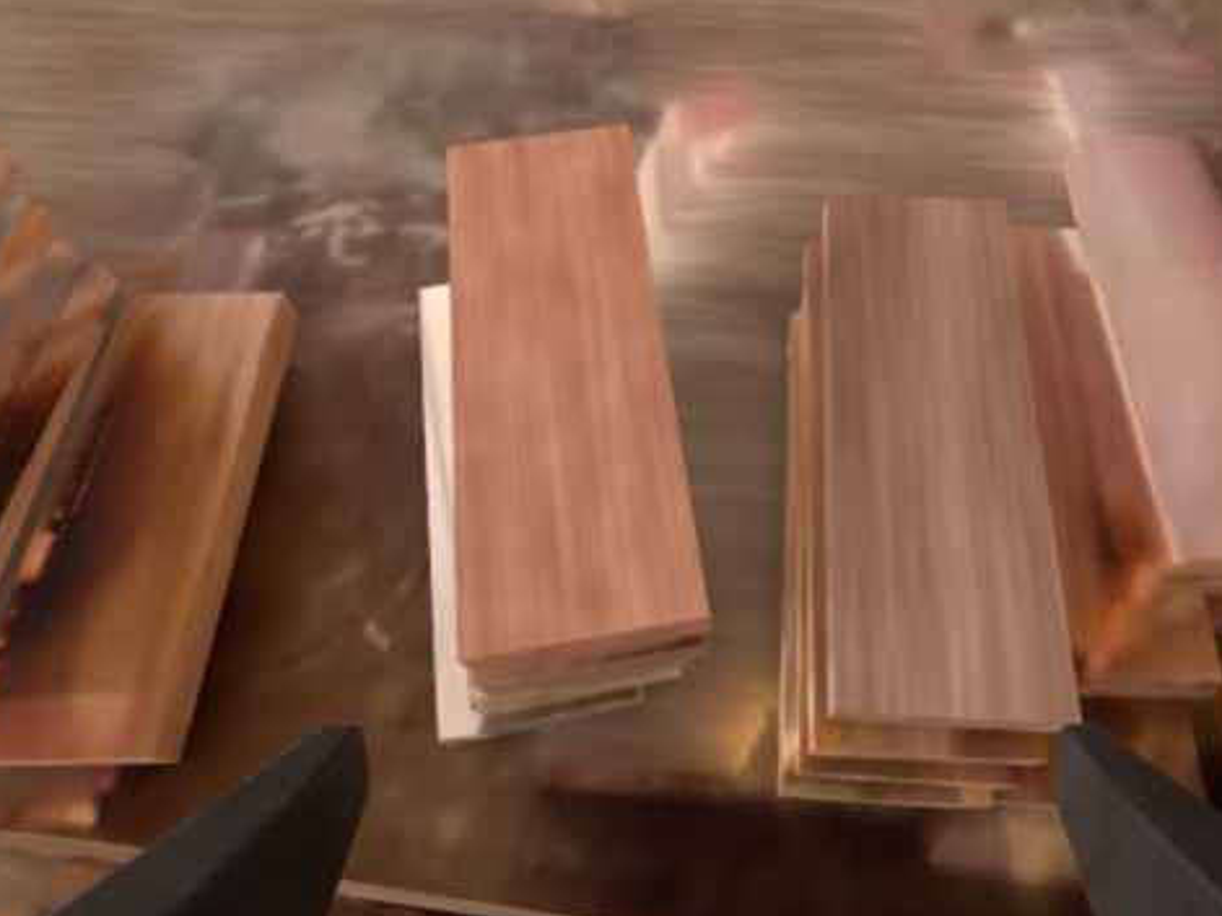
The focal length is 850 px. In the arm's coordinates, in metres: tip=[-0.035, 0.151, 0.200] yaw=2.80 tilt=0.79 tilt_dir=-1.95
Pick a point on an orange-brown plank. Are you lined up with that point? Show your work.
Orange-brown plank: at (167, 400)
Where the gripper would land if it went straight down: (687, 811)
Gap right in the image ≈ -0.229 m
Gap up in the image ≈ 0.157 m
Image right, in the arm's axes = (cos(yaw), sin(yaw)) = (cos(2.80), sin(2.80)) = (-0.942, 0.335)
Image up, in the arm's axes = (-sin(yaw), cos(yaw)) = (-0.335, -0.942)
Move = gap right × image right + gap up × image up = -0.229 × (-0.942, 0.335) + 0.157 × (-0.335, -0.942) = (0.163, -0.225) m
Goal = tip + move = (-0.035, 0.151) + (0.163, -0.225) = (0.128, -0.074) m
Length of the move = √(0.163² + (-0.225)²) = 0.278 m
Lined up (within 0.02 m)? 0.278 ≥ 0.02, so no
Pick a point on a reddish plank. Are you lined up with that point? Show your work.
Reddish plank: at (574, 320)
Where the gripper would land if it went straight down: (687, 811)
Gap right in the image ≈ -0.042 m
Gap up in the image ≈ 0.148 m
Image right, in the arm's axes = (cos(yaw), sin(yaw)) = (cos(2.80), sin(2.80)) = (-0.942, 0.335)
Image up, in the arm's axes = (-sin(yaw), cos(yaw)) = (-0.335, -0.942)
Move = gap right × image right + gap up × image up = -0.042 × (-0.942, 0.335) + 0.148 × (-0.335, -0.942) = (-0.010, -0.153) m
Goal = tip + move = (-0.035, 0.151) + (-0.010, -0.153) = (-0.045, -0.002) m
Length of the move = √((-0.010)² + (-0.153)²) = 0.153 m
Lined up (within 0.02 m)? 0.153 ≥ 0.02, so no
